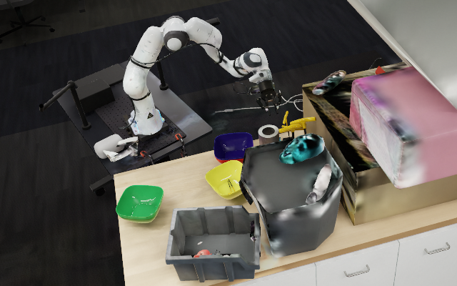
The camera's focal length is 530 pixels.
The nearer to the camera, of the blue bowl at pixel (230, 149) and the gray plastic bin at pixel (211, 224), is the gray plastic bin.
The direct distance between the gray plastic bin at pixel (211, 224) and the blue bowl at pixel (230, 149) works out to 2 ft.
